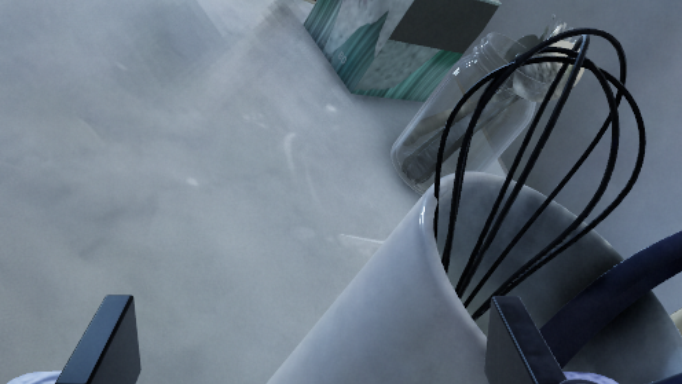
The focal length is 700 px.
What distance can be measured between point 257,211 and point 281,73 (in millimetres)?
195

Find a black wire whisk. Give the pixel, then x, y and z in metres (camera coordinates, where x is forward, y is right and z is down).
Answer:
(582,61), at (0.208, 0.070, -0.038)

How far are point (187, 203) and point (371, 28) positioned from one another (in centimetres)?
29.0

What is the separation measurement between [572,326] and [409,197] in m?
0.325

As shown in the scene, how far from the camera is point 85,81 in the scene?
48.9cm

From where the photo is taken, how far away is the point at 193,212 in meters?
0.453

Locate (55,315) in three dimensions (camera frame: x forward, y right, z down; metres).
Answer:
(0.349, -0.145, 0.063)

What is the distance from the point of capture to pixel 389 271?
0.241m

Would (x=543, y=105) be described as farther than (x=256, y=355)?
No

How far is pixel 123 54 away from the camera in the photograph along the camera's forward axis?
53.5cm

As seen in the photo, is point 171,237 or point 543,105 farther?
point 171,237

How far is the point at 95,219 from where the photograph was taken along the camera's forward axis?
1.334 ft

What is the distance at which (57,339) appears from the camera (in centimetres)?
34.1

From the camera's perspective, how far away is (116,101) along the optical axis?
0.492 meters

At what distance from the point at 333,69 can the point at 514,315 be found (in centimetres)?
56.2

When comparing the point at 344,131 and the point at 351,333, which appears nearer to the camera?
the point at 351,333

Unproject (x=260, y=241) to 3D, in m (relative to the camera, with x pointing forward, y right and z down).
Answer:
(0.468, -0.054, 0.033)

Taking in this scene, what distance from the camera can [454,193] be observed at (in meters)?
0.231
